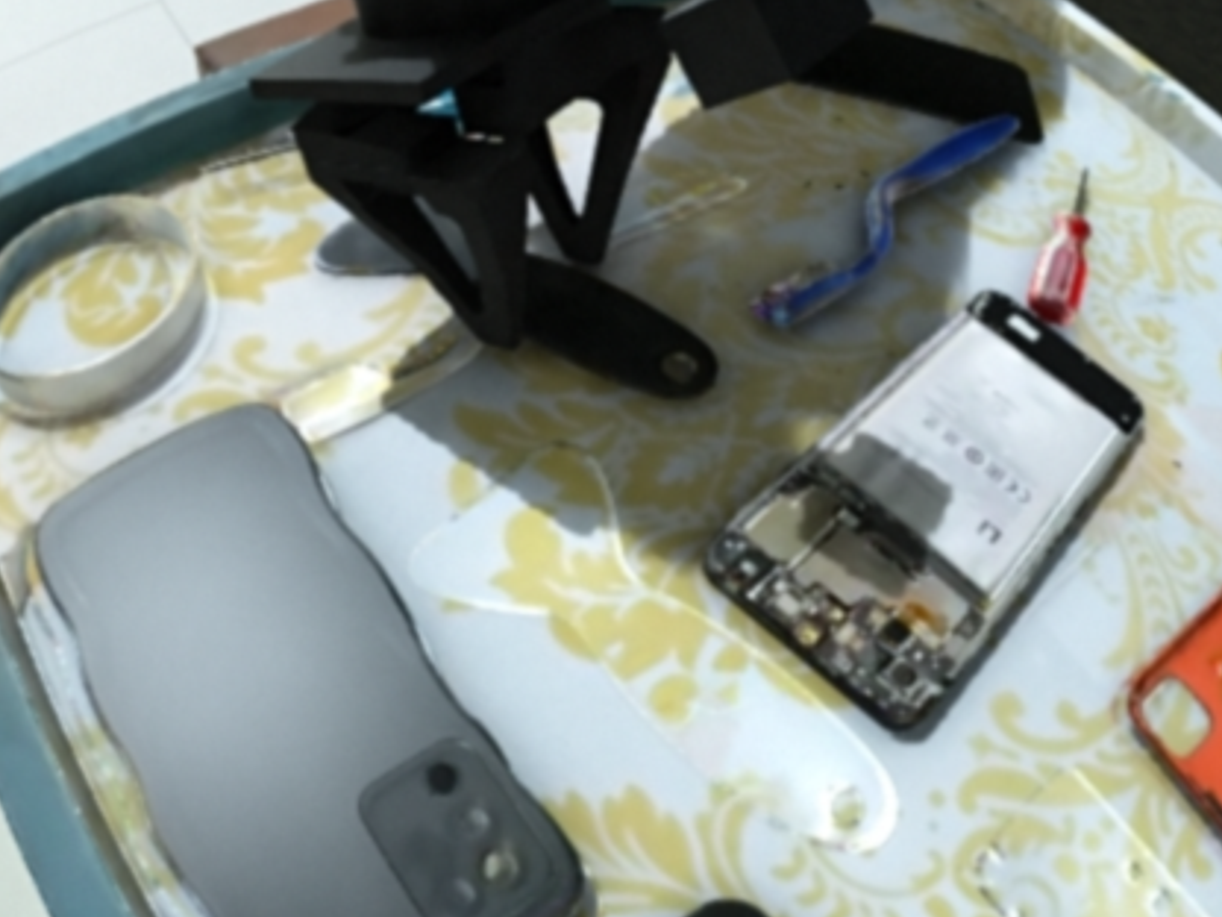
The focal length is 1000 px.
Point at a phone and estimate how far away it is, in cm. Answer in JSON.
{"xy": [941, 492], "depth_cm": 28.9}
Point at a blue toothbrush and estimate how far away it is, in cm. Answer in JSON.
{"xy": [806, 286], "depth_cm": 31.7}
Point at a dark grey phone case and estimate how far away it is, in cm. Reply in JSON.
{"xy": [345, 753], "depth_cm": 21.5}
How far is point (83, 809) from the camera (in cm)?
18.7
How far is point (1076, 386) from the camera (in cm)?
32.4
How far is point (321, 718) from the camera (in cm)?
21.8
